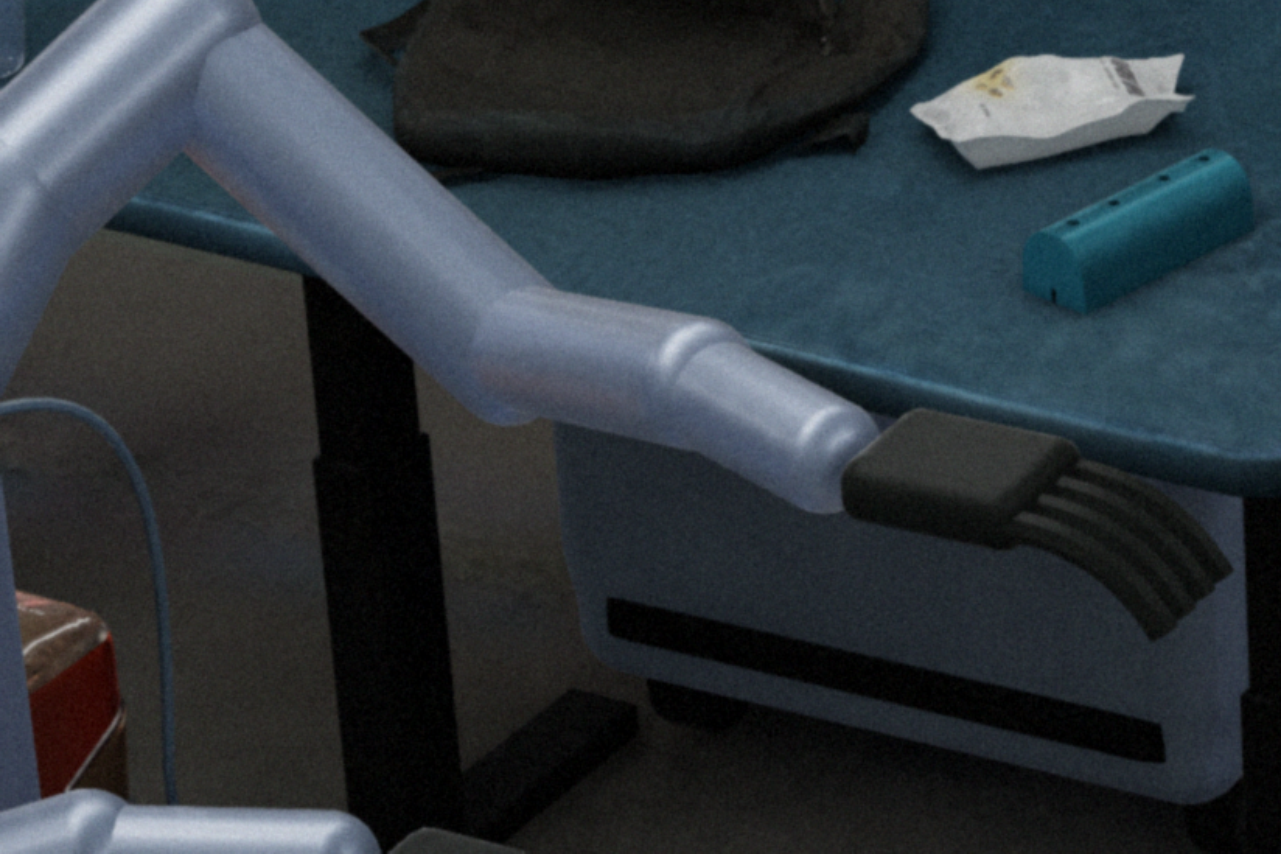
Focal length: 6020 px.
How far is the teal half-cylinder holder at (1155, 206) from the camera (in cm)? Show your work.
Real size ≈ 6.4 cm
Opposite edges: (1115, 193), (1157, 278)
Apparent size = sqrt((1157 - 1115)^2 + (278 - 193)^2) = 95 px
Depth = focal length * real size / apparent size = 6020 * 6.4 / 95 = 405.6 cm
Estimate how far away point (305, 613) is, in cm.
532.6
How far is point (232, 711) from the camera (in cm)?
517.2
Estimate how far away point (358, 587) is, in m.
4.750
